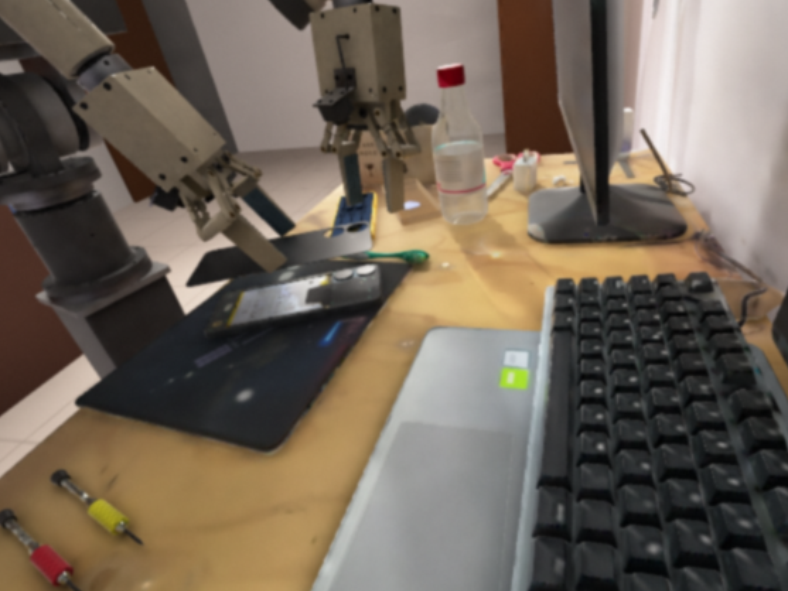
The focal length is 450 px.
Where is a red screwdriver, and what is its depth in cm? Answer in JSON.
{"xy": [60, 569], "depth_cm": 24.7}
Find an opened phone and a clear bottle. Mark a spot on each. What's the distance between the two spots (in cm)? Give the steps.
Opened phone: pixel (263, 306), depth ≈ 46.1 cm
Clear bottle: pixel (450, 161), depth ≈ 55.3 cm
Difference in the image plane ≈ 25.7 cm
Depth difference = 55.3 - 46.1 = 9.2 cm
Distance = sqrt(difference in the image plane^2 + depth difference^2) = sqrt(25.7^2 + 9.2^2) = 27.3 cm
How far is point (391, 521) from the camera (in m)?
0.24
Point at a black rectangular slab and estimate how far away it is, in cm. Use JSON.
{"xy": [311, 241], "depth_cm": 45.9}
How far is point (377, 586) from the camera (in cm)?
21.2
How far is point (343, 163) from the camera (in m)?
0.48
